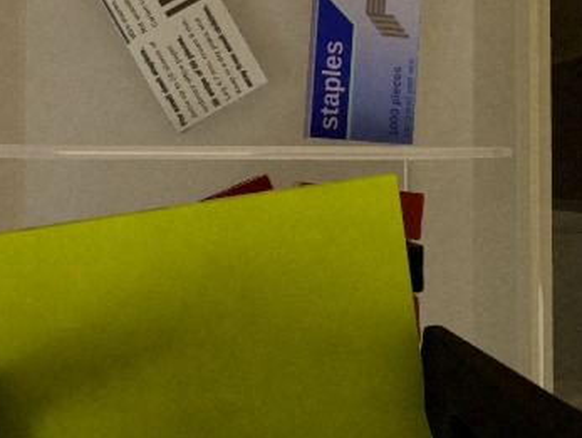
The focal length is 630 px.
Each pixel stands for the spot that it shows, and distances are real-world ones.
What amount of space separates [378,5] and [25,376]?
128 mm

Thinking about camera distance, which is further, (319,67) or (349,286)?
(319,67)

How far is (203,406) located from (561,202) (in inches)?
17.39

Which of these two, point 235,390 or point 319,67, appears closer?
point 235,390

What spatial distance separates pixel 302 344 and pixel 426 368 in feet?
0.07

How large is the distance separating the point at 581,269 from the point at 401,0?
1.969ft

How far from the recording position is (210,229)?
4.26 inches

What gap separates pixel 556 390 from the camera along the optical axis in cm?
98.2

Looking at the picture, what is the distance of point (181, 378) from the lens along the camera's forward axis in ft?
0.36

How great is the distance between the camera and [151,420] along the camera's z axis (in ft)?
0.36

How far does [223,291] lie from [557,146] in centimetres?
44.0

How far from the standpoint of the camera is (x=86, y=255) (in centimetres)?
10.6

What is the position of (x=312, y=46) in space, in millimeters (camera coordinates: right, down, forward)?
(6, -49, 175)

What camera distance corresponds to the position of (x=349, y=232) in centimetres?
11.2

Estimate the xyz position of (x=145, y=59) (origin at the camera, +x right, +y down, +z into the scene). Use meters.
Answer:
(-0.040, -0.043, 0.164)

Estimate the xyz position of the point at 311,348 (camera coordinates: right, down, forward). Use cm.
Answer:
(0.3, 2.2, 11.4)

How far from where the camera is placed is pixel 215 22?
166mm

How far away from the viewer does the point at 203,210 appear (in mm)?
108

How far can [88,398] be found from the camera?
4.30 inches

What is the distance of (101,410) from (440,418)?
5.8 cm
